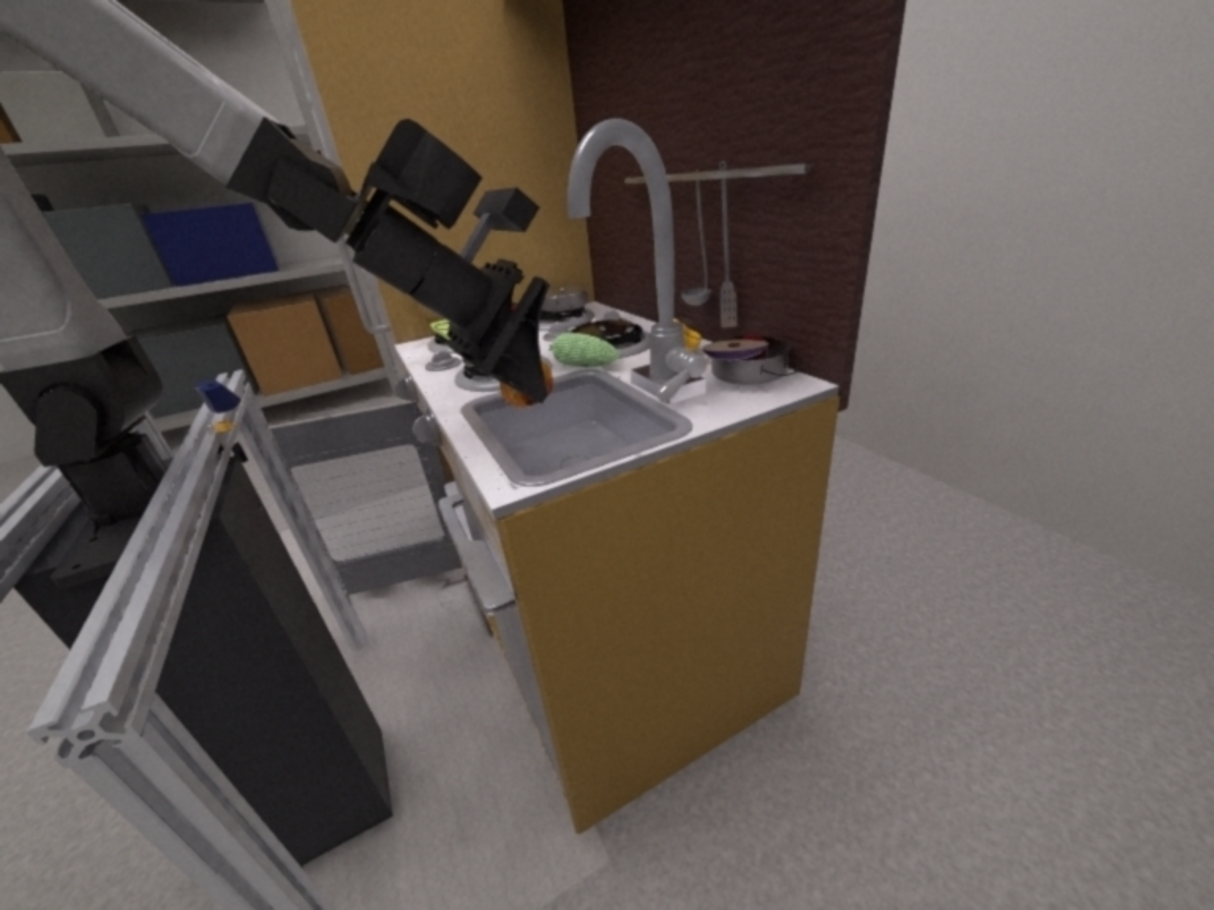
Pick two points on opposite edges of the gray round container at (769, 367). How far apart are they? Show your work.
Real size: about 8.2 cm
Edge pixels: (714, 376), (788, 352)
Size in the image = sqrt((788 - 714)^2 + (376 - 352)^2) = 78 px
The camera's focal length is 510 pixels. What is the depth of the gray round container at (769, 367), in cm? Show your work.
Distance = focal length * real size / size in the image = 510 * 8.2 / 78 = 53.6 cm
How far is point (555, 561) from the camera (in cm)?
44.5
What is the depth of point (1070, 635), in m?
0.82
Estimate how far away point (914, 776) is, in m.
0.66
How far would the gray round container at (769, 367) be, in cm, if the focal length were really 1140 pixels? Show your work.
Distance = focal length * real size / size in the image = 1140 * 8.2 / 78 = 119.8 cm
